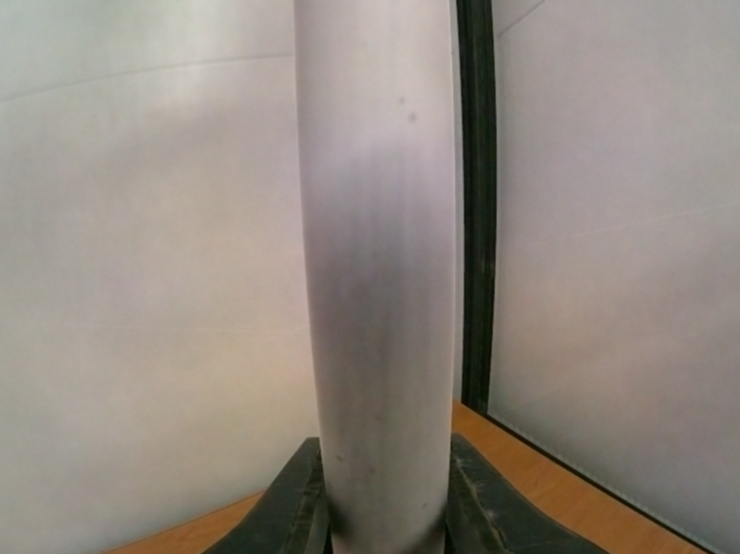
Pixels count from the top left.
> Measure the surface at x=213, y=419 to the white music stand @ x=388, y=406, straight line.
Around 46.6cm.
> quick check: the surface at x=15, y=436 or the white music stand @ x=388, y=406 closer to cam?
The white music stand @ x=388, y=406 is in front.
> Which has the larger depth value, the surface at x=526, y=221 or the surface at x=738, y=73?
My answer is the surface at x=526, y=221.
> Which is nearer to us in this shot, the surface at x=179, y=64 or the surface at x=213, y=419?
That's the surface at x=179, y=64.
> Between the surface at x=533, y=477 and the surface at x=463, y=7, what's the distance?
Approximately 54.2cm.
> Quick one: depth of the surface at x=533, y=477?
It's roughly 49.2cm from the lens.
